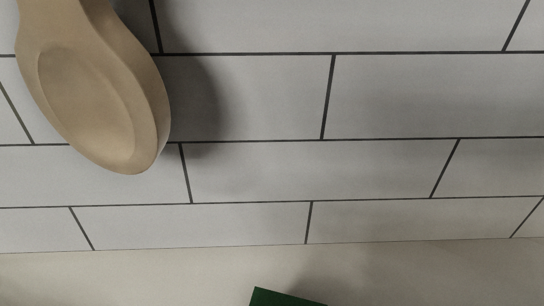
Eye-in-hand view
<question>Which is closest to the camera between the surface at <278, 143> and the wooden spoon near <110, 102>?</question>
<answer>the wooden spoon near <110, 102></answer>
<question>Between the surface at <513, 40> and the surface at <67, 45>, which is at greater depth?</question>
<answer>the surface at <513, 40></answer>
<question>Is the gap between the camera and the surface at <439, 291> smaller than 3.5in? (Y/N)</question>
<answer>N</answer>
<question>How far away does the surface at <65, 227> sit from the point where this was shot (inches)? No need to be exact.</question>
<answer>approx. 8in</answer>
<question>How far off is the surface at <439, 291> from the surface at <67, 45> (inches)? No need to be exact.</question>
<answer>approx. 7in</answer>
